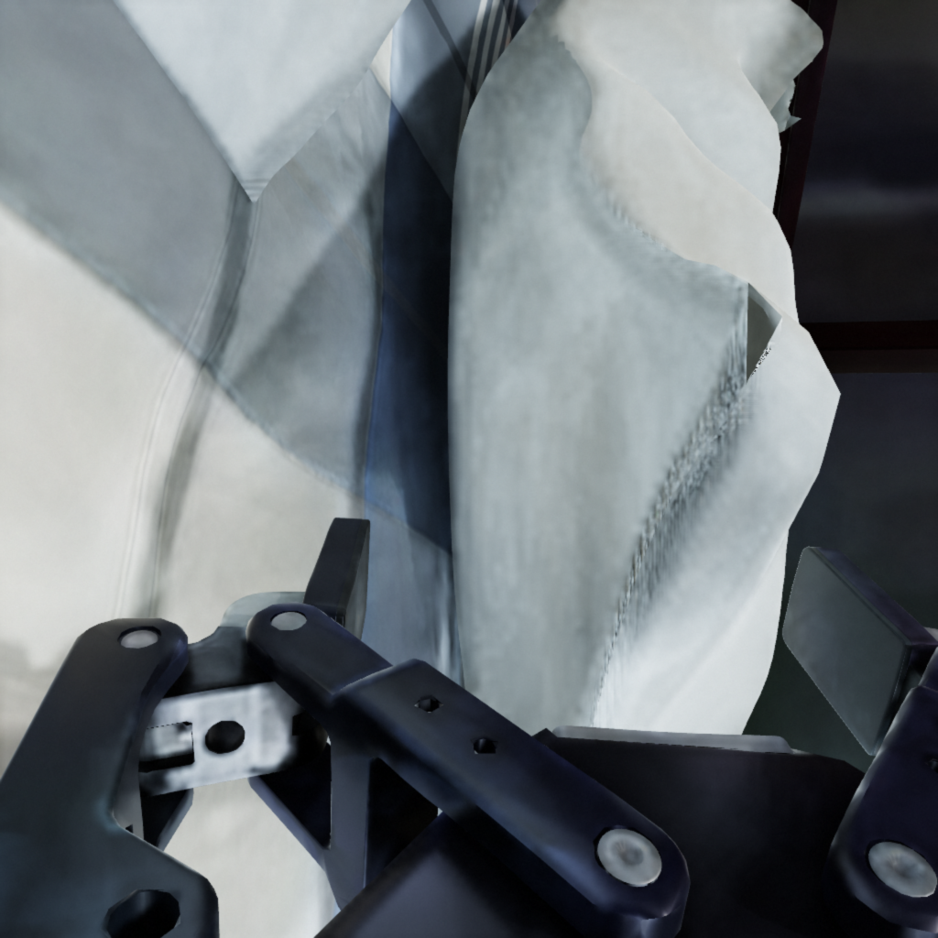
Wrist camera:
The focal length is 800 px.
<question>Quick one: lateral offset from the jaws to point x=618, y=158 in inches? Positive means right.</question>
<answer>+0.6</answer>
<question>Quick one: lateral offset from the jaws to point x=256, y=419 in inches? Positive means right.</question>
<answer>-2.9</answer>
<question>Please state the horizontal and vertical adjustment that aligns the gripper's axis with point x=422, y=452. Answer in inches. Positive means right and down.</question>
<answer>-1.3, +0.7</answer>
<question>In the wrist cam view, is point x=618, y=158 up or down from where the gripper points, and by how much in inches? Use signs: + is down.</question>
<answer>-3.1</answer>
